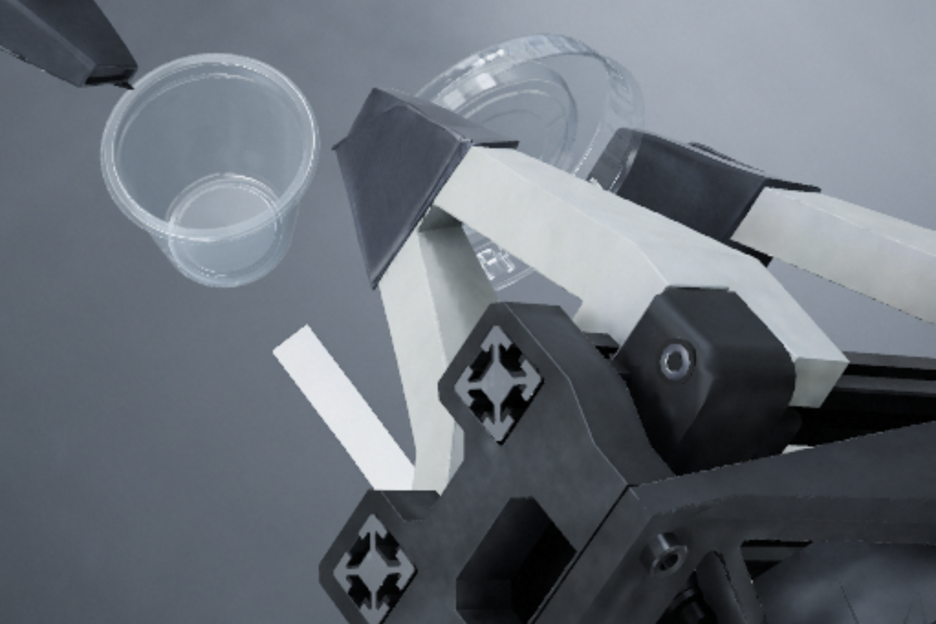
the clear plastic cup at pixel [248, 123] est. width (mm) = 44
